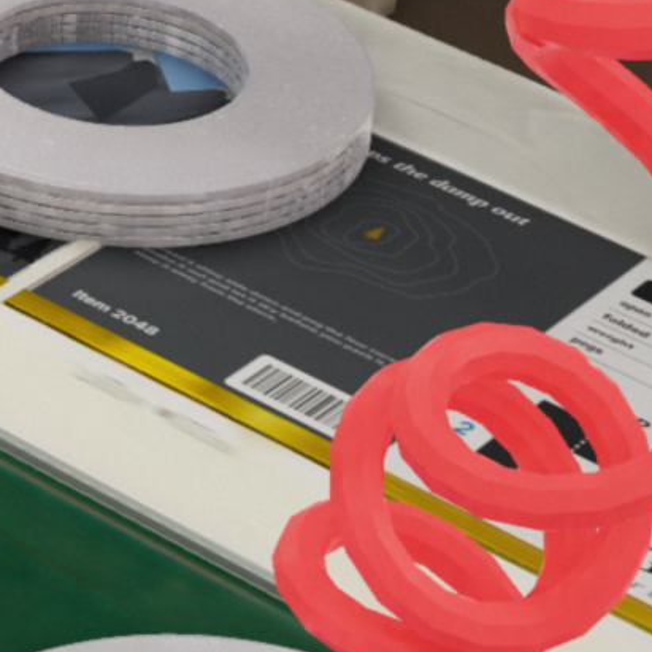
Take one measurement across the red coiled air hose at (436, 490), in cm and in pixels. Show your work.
Actual size ≈ 4.6 cm
Edges: (338, 425), (613, 608)
Size in the image = sqrt((613 - 338)^2 + (608 - 425)^2) = 330 px
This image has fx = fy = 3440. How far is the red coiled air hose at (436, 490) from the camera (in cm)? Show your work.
Depth = focal length * actual size / size in the image = 3440 * 4.6 / 330 = 48.0 cm
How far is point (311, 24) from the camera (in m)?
1.338
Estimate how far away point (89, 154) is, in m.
1.240
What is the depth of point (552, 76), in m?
0.438
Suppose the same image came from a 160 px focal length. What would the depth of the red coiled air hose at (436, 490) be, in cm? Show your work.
Depth = focal length * actual size / size in the image = 160 * 4.6 / 330 = 2.2 cm
